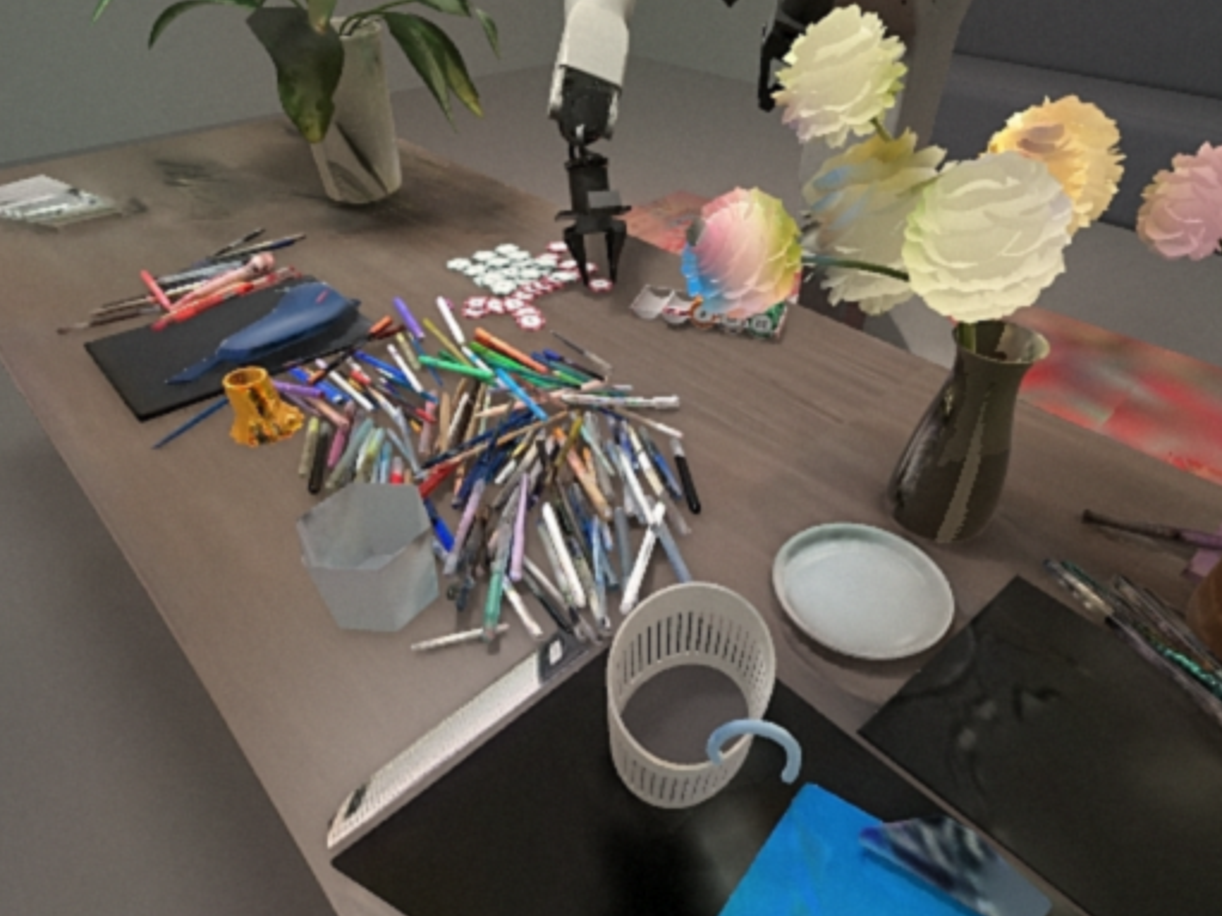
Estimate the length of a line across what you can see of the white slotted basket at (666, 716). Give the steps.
True size ≈ 14.8 cm
Edges: (666, 588), (715, 791)
Apparent size = √((715 − 666)² + (791 − 588)²) = 209 px
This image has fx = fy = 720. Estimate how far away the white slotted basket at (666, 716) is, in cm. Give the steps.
Distance from the camera = focal length × true size / apparent size = 720 × 14.8 / 209 = 51.0 cm
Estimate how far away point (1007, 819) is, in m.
0.493
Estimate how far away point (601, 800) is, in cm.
50.1
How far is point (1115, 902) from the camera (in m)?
0.455
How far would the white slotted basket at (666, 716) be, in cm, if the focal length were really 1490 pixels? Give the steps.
Distance from the camera = focal length × true size / apparent size = 1490 × 14.8 / 209 = 105.5 cm
